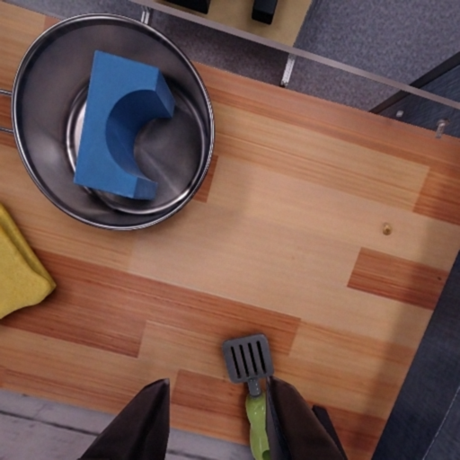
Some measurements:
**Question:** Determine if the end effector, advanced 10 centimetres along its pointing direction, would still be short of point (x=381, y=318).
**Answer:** no

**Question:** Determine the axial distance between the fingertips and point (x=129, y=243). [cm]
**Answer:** 4.1 centimetres

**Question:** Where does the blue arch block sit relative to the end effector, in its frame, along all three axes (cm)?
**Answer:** 5.3 centimetres to the left, 13.1 centimetres up, 0.7 centimetres forward

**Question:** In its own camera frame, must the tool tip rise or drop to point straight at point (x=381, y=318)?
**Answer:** up

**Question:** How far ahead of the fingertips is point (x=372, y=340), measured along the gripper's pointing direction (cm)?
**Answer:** 5.3 centimetres

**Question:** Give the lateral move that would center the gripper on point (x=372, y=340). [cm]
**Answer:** 10.8 centimetres to the right

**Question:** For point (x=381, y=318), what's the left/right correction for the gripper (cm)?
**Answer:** 11.3 centimetres to the right

